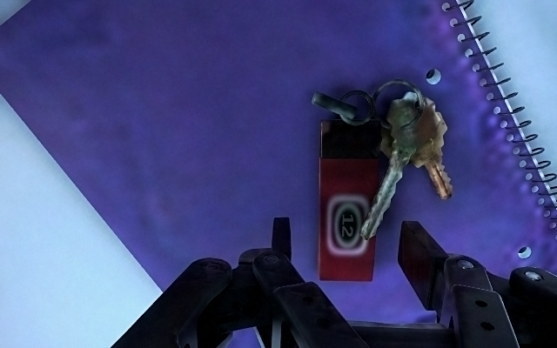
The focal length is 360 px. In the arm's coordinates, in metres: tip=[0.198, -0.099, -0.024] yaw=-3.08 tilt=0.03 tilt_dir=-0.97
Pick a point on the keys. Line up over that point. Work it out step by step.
Keys: at (418, 136)
Where the gripper would land: (339, 225)
Gap right in the image ≈ 0.034 m
Gap up in the image ≈ 0.045 m
Image right, in the arm's axes = (cos(yaw), sin(yaw)) = (cos(-3.08), sin(-3.08)) = (-0.998, -0.062)
Image up, in the arm's axes = (-sin(yaw), cos(yaw)) = (0.062, -0.998)
Move = gap right × image right + gap up × image up = 0.034 × (-0.998, -0.062) + 0.045 × (0.062, -0.998) = (-0.031, -0.047) m
Goal = tip + move = (0.198, -0.099) + (-0.031, -0.047) = (0.167, -0.146) m
Distance to move = √((-0.031)² + (-0.047)²) = 0.056 m
Lined up already (within 0.02 m)? 0.056 ≥ 0.02, so no
